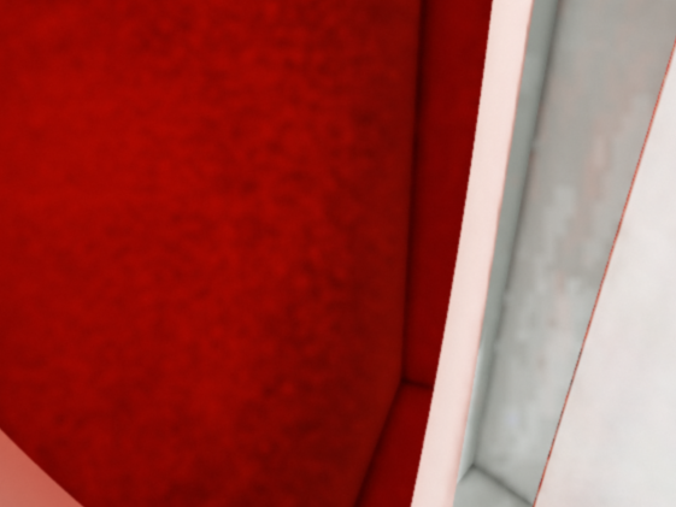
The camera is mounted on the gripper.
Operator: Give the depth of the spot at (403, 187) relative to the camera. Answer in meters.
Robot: Roughly 0.212 m.
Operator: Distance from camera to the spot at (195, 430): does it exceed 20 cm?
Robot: No.
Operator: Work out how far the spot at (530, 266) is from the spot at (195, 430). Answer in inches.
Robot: It's about 13.4 in.
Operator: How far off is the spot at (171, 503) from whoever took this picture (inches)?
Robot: 3.2 in, roughly.
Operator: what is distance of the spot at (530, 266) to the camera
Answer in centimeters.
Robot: 36.6 cm, roughly.
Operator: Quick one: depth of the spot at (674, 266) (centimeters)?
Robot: It's about 7.8 cm away.
